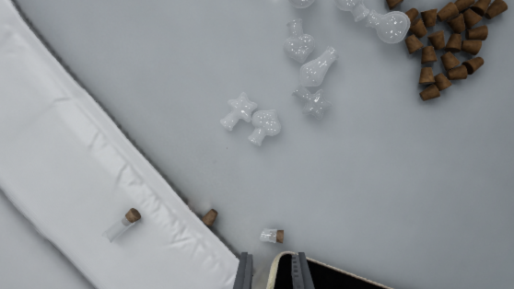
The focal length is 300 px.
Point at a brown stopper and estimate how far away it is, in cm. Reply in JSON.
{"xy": [476, 63], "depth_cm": 18.2}
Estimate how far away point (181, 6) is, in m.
0.196
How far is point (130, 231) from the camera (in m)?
0.201
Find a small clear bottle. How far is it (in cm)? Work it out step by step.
Position in the image: (389, 33)
Opposite edges: (365, 26), (408, 27)
Apparent size = √((408 - 365)² + (27 - 26)²) = 43 px
Physical size ≈ 2.5 cm
Depth = focal length × physical size / apparent size = 300 × 2.5 / 43 = 17.4 cm
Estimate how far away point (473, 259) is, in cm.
20.9
